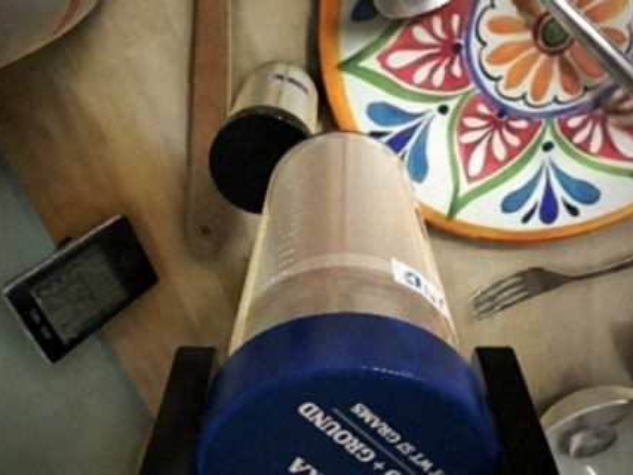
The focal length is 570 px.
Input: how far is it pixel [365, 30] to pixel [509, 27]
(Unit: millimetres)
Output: 83 mm
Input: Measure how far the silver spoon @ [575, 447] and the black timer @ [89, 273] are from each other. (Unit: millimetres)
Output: 420 mm
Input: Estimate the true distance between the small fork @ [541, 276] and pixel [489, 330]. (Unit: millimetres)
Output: 60 mm
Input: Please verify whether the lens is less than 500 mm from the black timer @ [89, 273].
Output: yes
